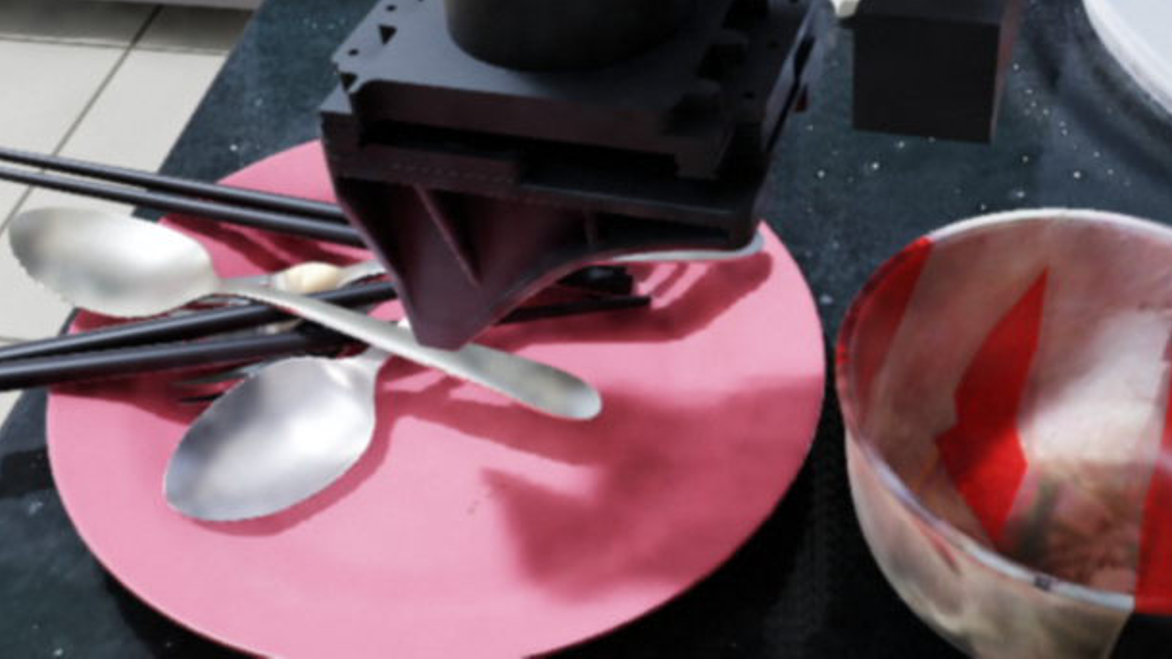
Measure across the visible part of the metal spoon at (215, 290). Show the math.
Physical size ≈ 18.1 cm
Endpoints: (7, 238), (587, 383)
Size in the image = √((587 − 7)² + (383 − 238)²) = 598 px
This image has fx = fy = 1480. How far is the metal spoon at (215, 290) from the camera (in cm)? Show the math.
Depth = focal length × physical size / size in the image = 1480 × 18.1 / 598 = 44.8 cm
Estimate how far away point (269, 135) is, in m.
0.55
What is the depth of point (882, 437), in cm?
39.5
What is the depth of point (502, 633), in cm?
35.7
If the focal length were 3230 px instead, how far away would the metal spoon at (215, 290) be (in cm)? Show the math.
Depth = focal length × physical size / size in the image = 3230 × 18.1 / 598 = 97.8 cm
